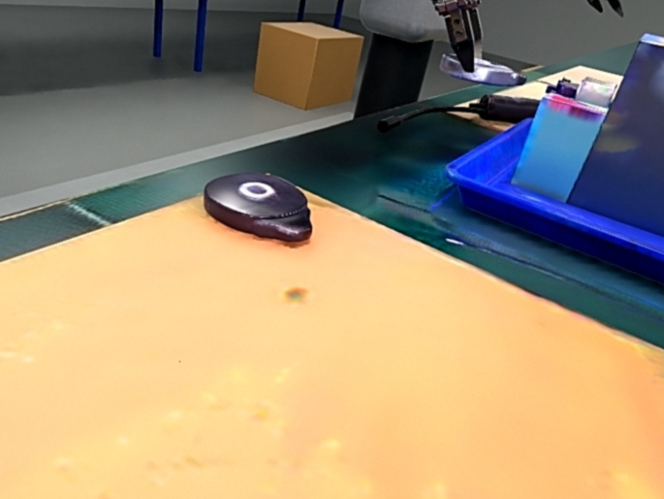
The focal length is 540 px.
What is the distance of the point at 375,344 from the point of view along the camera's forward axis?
28.1cm

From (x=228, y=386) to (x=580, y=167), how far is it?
0.42 meters

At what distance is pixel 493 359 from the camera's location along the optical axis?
0.29 m

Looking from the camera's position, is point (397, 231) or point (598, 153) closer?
point (397, 231)

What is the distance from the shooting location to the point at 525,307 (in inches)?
13.50

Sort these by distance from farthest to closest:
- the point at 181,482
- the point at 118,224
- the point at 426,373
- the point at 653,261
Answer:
1. the point at 653,261
2. the point at 118,224
3. the point at 426,373
4. the point at 181,482

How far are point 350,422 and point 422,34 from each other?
94.7 cm

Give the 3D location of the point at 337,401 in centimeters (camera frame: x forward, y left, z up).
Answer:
(24.0, -0.2, -6.7)

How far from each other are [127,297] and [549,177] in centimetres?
42.2

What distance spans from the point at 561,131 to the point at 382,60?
2.145ft

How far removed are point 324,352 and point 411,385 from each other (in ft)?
0.15

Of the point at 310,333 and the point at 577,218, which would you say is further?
the point at 577,218

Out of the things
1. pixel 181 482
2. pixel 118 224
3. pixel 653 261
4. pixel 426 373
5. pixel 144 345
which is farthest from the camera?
pixel 653 261

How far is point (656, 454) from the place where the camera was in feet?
0.83

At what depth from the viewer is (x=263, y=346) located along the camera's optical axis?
0.858 feet

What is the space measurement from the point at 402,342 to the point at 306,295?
60mm

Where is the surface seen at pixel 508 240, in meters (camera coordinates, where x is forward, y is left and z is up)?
(0.439, -0.141, 0.007)

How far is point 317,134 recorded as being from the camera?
58.8cm

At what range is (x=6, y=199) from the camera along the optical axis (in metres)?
1.80

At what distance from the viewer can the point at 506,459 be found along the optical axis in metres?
0.23

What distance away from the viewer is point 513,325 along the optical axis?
322 mm

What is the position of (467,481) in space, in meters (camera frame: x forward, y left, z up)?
(0.217, -0.053, -0.091)

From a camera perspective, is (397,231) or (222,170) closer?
(397,231)
